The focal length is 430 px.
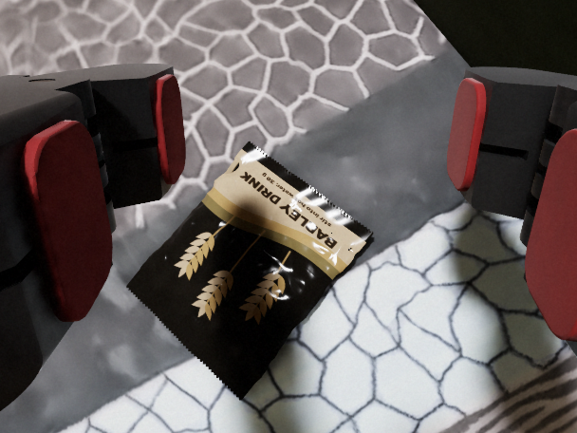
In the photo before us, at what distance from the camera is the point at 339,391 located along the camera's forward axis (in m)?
0.235

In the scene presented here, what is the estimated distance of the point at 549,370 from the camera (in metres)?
0.219

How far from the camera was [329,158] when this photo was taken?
0.902ft

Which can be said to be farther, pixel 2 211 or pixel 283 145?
pixel 283 145

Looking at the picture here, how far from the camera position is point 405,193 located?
0.259 m

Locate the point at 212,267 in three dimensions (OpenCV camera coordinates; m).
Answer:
(-0.046, 0.030, 0.256)

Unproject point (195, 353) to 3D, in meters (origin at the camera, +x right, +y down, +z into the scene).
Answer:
(-0.054, 0.080, 0.250)

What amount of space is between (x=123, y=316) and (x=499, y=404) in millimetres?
220

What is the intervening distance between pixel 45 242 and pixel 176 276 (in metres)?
0.200

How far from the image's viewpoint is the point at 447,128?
266 millimetres

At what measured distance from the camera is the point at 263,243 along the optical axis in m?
0.251

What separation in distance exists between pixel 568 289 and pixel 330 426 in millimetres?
190

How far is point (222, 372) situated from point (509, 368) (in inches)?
6.11

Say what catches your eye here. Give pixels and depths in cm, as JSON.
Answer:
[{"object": "black drink sachet", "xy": [260, 266], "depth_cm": 24.8}]

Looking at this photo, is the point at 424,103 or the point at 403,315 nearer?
the point at 403,315

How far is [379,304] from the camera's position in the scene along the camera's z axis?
24.4cm

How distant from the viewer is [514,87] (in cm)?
11.5

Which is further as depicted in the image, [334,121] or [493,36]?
[334,121]
